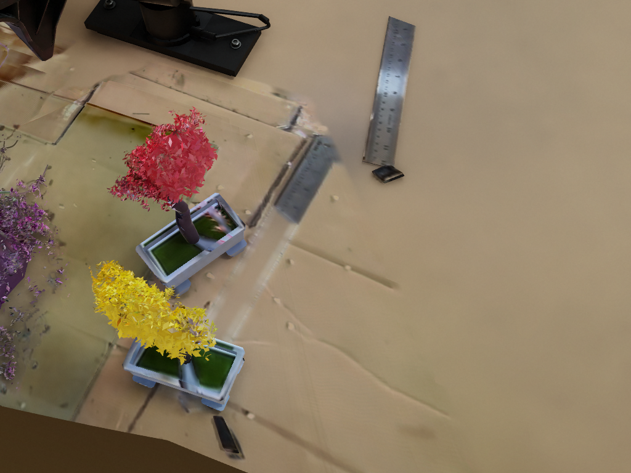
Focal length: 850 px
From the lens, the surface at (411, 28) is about 1.05 m away.
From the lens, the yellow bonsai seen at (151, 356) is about 0.82 m away.
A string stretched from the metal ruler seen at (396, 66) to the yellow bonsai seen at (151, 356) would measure 0.46 m.
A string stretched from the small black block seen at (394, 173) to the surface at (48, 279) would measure 0.39 m.
